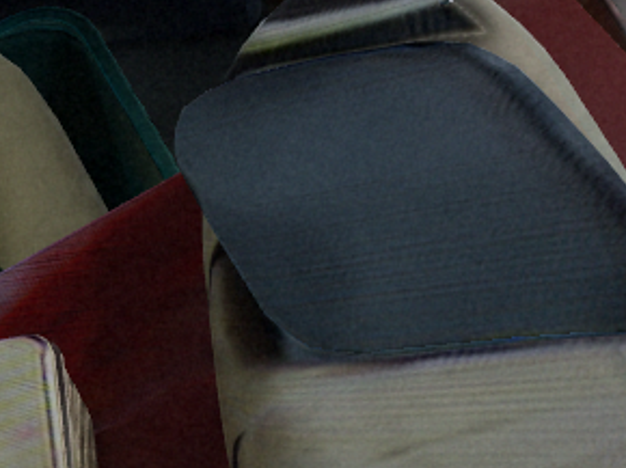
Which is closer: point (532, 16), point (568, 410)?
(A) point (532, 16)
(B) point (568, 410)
(B) point (568, 410)

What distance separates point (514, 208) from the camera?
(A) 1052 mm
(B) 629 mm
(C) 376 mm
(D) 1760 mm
(B) 629 mm

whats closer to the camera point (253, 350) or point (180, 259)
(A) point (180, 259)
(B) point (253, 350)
(B) point (253, 350)

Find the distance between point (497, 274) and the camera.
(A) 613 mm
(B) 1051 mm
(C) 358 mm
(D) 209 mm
(A) 613 mm

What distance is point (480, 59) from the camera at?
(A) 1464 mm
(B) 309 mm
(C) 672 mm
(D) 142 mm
(C) 672 mm

